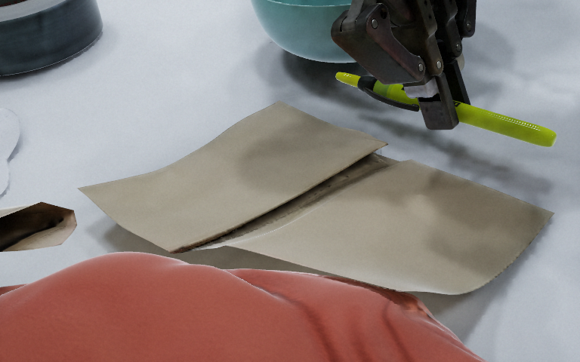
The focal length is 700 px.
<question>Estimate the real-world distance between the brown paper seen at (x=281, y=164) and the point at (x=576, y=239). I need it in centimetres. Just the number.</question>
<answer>17.3</answer>
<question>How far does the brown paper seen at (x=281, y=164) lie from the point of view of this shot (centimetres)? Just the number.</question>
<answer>42.8</answer>
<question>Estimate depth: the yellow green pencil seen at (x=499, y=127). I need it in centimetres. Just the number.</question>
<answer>42.2</answer>
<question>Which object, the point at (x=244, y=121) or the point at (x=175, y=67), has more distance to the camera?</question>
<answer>point at (x=175, y=67)</answer>
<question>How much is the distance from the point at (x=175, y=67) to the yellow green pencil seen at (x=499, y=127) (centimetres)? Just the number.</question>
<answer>28.8</answer>
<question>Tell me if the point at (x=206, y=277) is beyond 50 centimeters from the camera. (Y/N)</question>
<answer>N</answer>
